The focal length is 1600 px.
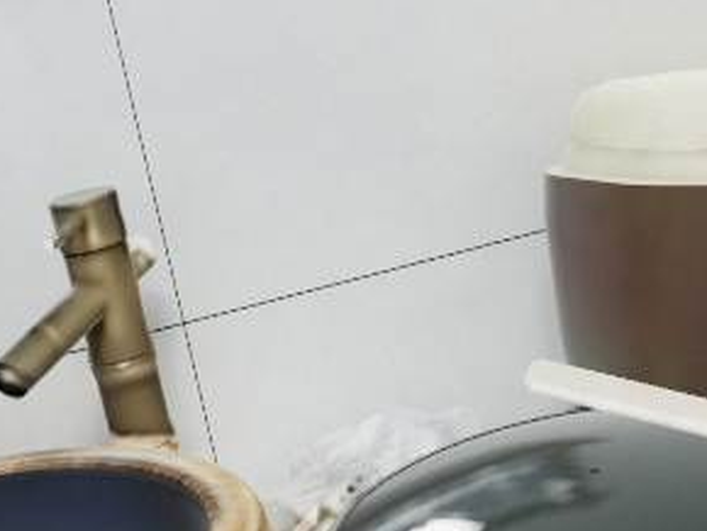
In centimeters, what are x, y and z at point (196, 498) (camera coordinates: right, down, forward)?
(-8.6, 12.7, 87.1)

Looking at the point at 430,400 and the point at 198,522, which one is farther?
the point at 430,400

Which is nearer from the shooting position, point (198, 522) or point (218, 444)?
point (198, 522)

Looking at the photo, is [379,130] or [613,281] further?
[379,130]

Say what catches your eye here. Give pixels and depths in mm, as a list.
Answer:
- cookware [525, 515]: 762 mm

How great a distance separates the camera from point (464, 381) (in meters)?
1.15

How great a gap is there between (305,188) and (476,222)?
0.410 ft

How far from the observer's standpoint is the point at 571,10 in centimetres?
111.9

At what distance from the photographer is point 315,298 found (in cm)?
111.1

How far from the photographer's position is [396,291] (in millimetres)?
1124

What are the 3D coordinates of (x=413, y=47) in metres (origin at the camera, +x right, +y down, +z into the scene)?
(0.040, -0.148, 1.095)

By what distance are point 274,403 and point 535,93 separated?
280 mm

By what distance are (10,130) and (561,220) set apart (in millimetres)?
359

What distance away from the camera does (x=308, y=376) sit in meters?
1.12

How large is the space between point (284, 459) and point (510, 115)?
0.29 meters

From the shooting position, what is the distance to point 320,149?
3.584 feet

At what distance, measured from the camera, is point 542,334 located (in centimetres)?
115.8

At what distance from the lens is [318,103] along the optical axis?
3.563 ft
